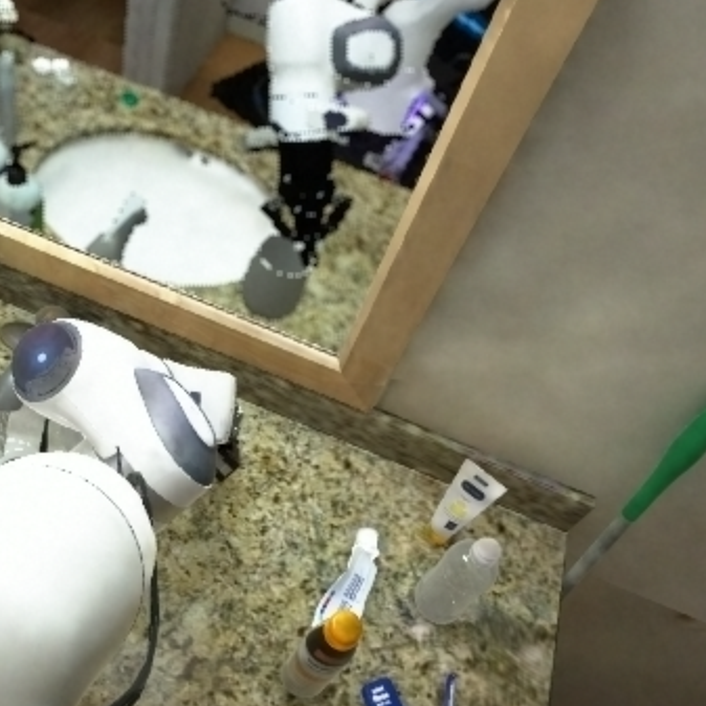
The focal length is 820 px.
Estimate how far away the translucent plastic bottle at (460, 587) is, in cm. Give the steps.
Physical size ≈ 5.7 cm
Edge pixels: (437, 563), (474, 601)
Size in pixels = √((474 − 437)² + (601 − 563)²) = 53 px
Depth = focal length × physical size / size in pixels = 820 × 5.7 / 53 = 88.2 cm
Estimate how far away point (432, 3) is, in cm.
67.2
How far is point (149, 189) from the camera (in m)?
0.925
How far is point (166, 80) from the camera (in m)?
0.812
